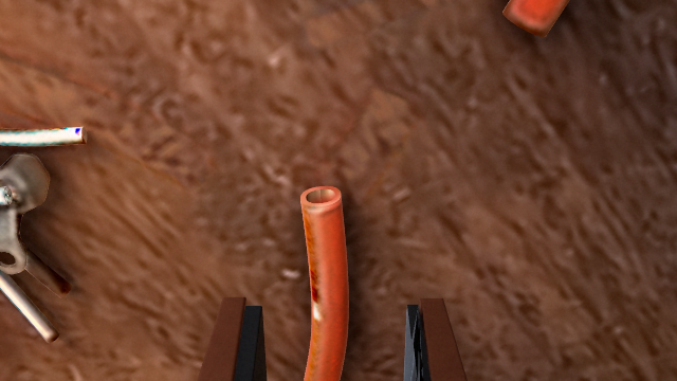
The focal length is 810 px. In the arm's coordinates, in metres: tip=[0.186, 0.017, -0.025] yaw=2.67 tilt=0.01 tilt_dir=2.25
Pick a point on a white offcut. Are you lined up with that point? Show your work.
White offcut: at (35, 134)
Where the gripper would land: (333, 304)
Error right in the picture: about -0.055 m
Error up in the picture: about 0.037 m
Picture right, in the arm's axes = (cos(yaw), sin(yaw)) = (cos(2.67), sin(2.67)) = (-0.891, 0.454)
Picture up, in the arm's axes = (-sin(yaw), cos(yaw)) = (-0.454, -0.891)
Move = error right * picture right + error up * picture up = -0.055 * (-0.891, 0.454) + 0.037 * (-0.454, -0.891) = (0.032, -0.058) m
Target = tip + move = (0.186, 0.017) + (0.032, -0.058) = (0.218, -0.041) m
Distance to move = sqrt(0.032^2 + (-0.058)^2) = 0.066 m
Lined up (within 0.02 m)? 0.066 >= 0.02, so no
